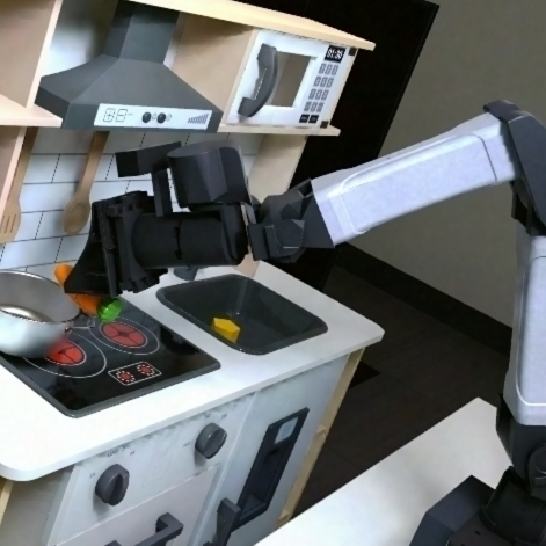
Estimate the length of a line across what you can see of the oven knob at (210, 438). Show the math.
True size: about 3.8 cm
Edges: (201, 454), (219, 426)
Apparent size = sqrt((219 - 201)^2 + (454 - 426)^2) = 33 px
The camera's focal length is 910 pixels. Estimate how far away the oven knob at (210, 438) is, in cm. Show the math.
Distance = focal length * true size / apparent size = 910 * 3.8 / 33 = 104.8 cm
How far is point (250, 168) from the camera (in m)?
1.425
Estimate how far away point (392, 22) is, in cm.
257.9
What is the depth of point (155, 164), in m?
0.916
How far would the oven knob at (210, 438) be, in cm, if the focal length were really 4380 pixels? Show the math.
Distance = focal length * true size / apparent size = 4380 * 3.8 / 33 = 504.4 cm
